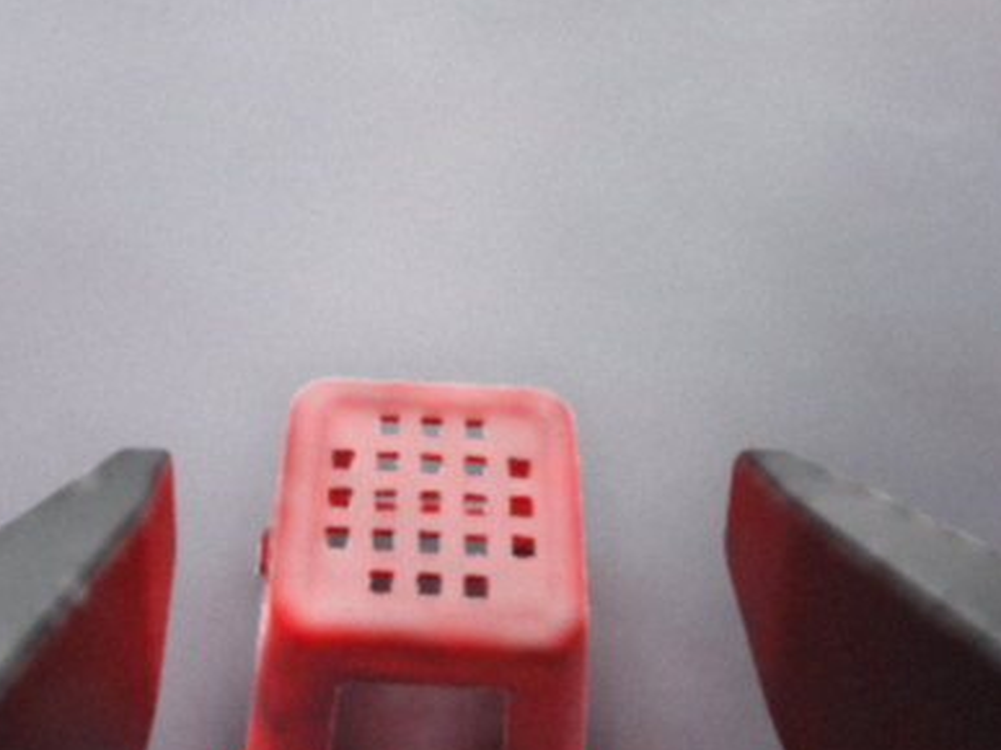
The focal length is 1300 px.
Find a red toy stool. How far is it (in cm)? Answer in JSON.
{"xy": [293, 653], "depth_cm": 11.5}
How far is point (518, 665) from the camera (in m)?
0.114
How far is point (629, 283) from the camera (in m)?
0.192
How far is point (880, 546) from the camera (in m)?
0.085
